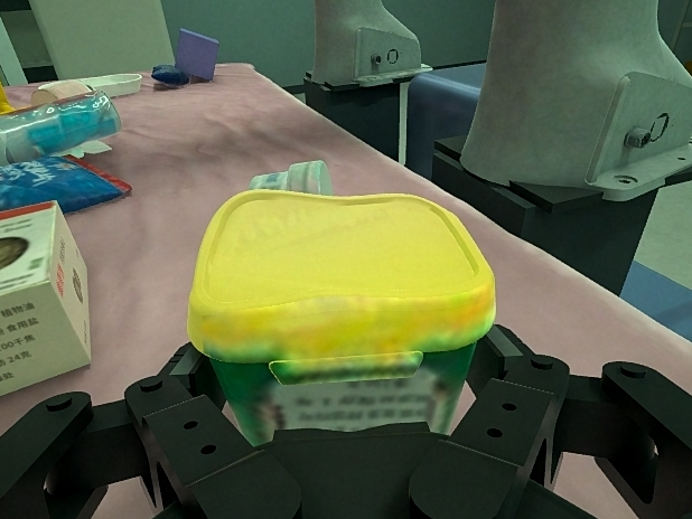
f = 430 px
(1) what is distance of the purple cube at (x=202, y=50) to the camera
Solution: 32.1 inches
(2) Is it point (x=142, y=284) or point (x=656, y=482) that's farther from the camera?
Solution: point (x=142, y=284)
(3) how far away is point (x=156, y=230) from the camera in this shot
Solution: 12.7 inches
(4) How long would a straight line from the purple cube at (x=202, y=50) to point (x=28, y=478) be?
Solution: 34.8 inches
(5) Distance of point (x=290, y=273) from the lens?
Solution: 4.8 inches
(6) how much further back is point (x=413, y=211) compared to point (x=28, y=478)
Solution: 3.2 inches
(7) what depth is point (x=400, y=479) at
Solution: 2.8 inches
